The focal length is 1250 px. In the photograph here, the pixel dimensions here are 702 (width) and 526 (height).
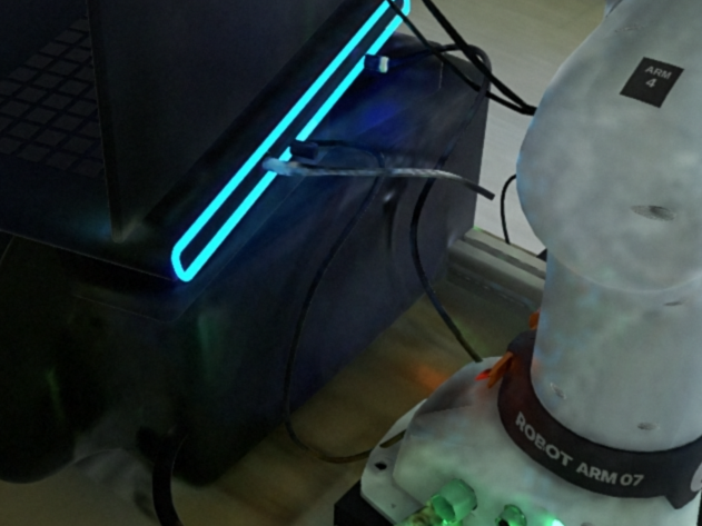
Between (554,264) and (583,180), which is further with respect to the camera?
(554,264)

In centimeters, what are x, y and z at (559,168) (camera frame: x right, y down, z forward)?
(8.4, -3.8, 50.6)

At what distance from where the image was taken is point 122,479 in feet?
2.930

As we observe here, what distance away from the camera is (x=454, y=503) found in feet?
2.439

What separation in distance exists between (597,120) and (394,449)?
399 millimetres

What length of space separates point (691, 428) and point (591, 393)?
6.1cm

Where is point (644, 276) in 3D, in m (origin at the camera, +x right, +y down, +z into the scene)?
(0.122, 0.006, 0.515)

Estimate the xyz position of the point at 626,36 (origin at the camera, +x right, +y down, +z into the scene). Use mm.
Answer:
(115, -95, 522)

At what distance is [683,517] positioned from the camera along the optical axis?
721 millimetres

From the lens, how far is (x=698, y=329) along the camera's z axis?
0.606 metres

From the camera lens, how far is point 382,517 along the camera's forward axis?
0.800m

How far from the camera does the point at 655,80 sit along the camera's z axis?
49.5 centimetres

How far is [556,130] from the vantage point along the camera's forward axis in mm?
507

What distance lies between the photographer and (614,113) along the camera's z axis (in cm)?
49.1

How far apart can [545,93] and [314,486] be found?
440 mm

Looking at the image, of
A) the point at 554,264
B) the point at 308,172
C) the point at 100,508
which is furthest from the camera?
the point at 100,508

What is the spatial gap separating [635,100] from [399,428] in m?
0.416

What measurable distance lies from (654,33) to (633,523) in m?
0.307

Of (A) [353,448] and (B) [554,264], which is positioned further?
(A) [353,448]

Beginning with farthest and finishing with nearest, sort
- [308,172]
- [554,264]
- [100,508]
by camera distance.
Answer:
1. [100,508]
2. [308,172]
3. [554,264]

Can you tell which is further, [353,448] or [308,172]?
[353,448]

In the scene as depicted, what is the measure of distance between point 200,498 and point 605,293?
1.326 feet

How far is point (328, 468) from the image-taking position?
90.8 centimetres
